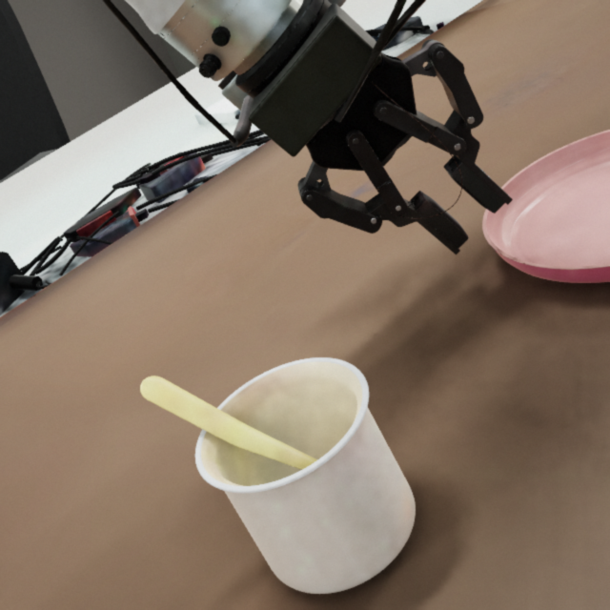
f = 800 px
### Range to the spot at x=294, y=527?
approx. 38.1cm

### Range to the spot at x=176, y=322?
approx. 74.2cm

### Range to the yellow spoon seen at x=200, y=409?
approx. 42.0cm

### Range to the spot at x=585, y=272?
approx. 50.6cm

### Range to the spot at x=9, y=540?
approx. 56.4cm

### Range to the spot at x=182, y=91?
approx. 49.5cm

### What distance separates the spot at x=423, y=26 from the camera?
approx. 124.5cm

